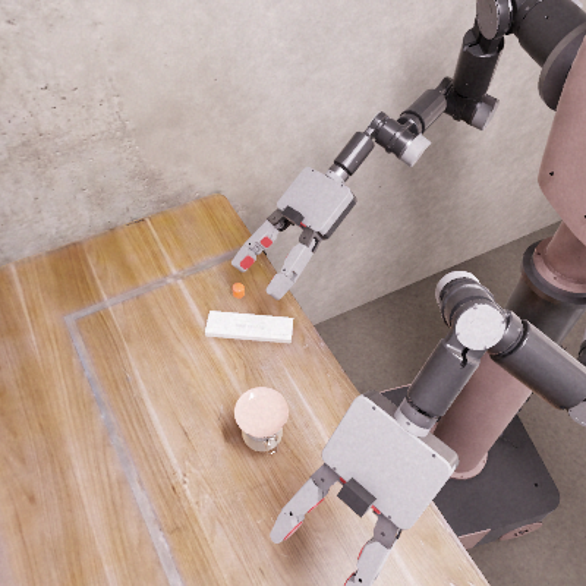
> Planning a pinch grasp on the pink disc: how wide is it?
0.10 m
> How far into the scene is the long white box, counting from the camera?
1.27 m
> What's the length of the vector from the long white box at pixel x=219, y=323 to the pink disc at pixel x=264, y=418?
0.30 m
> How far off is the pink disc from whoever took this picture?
1.05 m
